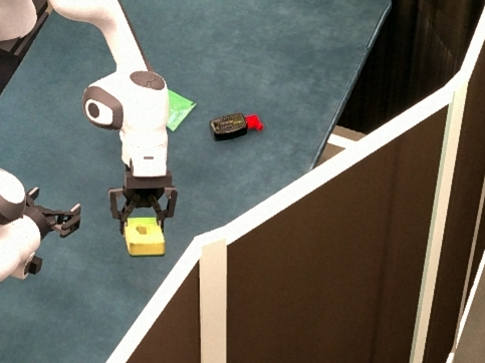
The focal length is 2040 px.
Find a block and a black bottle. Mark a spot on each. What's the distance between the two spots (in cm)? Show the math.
Block: pixel (145, 229), depth: about 410.1 cm
Black bottle: pixel (226, 131), depth: about 440.1 cm
Offset across the image: about 27.0 cm
Depth offset = 440.1 - 410.1 = 30.0 cm
Straight-line distance = sqrt(offset across the image^2 + depth offset^2) = sqrt(27.0^2 + 30.0^2) = 40.4 cm
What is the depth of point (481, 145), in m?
3.913
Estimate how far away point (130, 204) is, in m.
4.061
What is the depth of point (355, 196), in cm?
327.6
